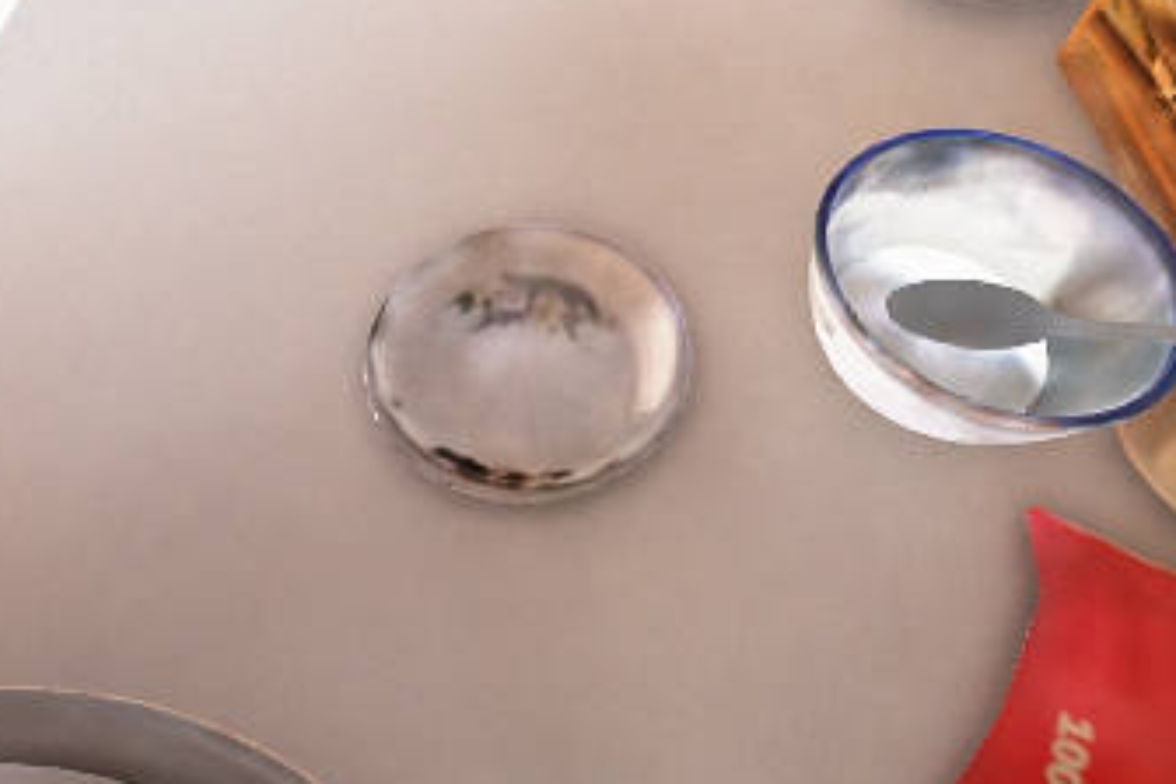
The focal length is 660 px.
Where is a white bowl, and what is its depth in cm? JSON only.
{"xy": [1090, 246], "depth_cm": 21.2}
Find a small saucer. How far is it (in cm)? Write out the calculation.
Pixel: (509, 400)
Endpoints: (364, 362), (688, 362)
Span in pixels = 688 - 364 = 324 px
True span ≈ 10.9 cm
Distance from the camera = focal length × true span / span in pixels = 660 × 10.9 / 324 = 22.2 cm
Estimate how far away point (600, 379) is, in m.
0.232
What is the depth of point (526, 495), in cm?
20.1
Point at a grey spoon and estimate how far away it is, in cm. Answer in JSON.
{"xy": [925, 306], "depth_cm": 22.0}
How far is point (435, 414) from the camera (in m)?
0.223
